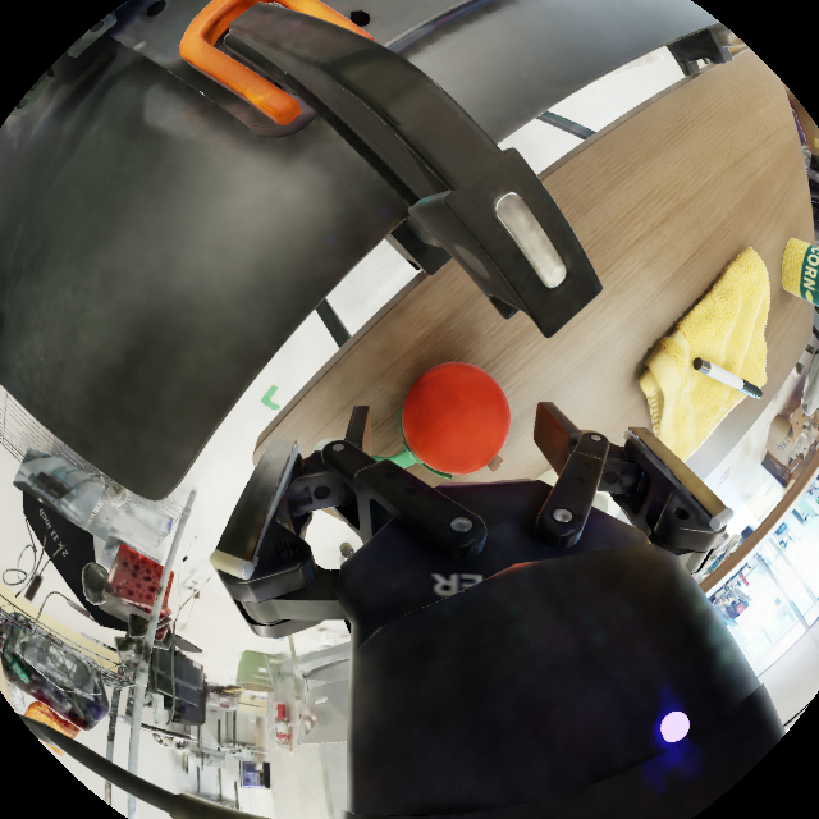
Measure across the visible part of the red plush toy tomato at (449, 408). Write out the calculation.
True span ≈ 5.6 cm
Edges: (434, 473), (460, 362)
Span in the image = √((460 - 434)² + (473 - 362)²) = 114 px
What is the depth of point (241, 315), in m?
0.088
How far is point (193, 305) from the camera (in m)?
0.083
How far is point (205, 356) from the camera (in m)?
0.091
